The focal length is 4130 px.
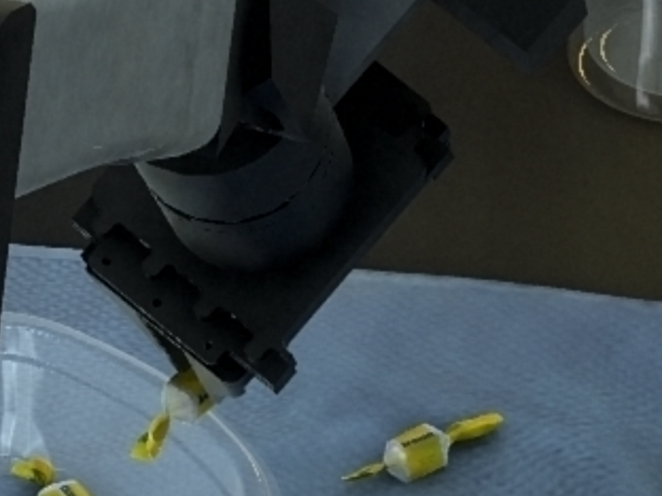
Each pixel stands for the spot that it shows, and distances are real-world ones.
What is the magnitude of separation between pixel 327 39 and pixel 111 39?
13.3 cm

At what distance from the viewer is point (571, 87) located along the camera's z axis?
5.218 ft

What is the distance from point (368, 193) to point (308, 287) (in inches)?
1.28

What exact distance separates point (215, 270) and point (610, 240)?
0.34m

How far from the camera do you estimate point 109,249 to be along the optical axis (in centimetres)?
121.3

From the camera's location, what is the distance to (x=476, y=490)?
1386 mm

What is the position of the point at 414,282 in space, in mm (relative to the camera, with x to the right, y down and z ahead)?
(30, 12, 1475)

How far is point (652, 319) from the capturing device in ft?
4.79

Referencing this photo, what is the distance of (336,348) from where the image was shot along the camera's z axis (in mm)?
1440

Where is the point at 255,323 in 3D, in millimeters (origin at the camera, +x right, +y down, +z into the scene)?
(-22, 22, 1196)

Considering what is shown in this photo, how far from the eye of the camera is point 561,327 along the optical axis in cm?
145.4

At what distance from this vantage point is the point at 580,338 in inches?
57.09

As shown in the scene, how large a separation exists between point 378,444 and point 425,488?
2.6 centimetres

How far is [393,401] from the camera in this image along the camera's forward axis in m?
1.41
